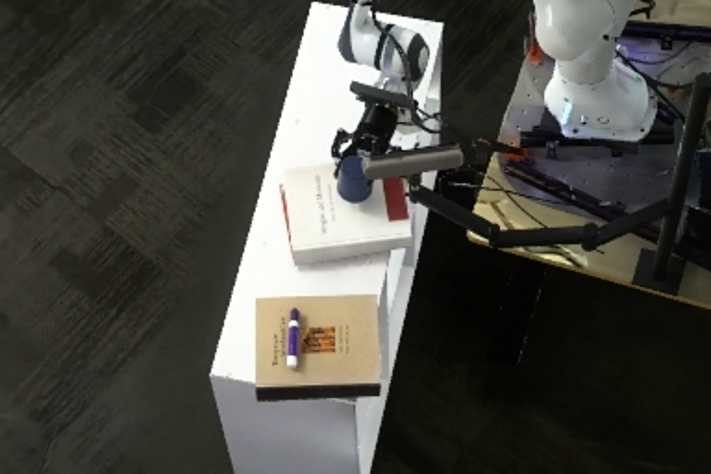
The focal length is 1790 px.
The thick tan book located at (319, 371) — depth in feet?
11.4
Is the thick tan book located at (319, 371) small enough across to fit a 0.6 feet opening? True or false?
False
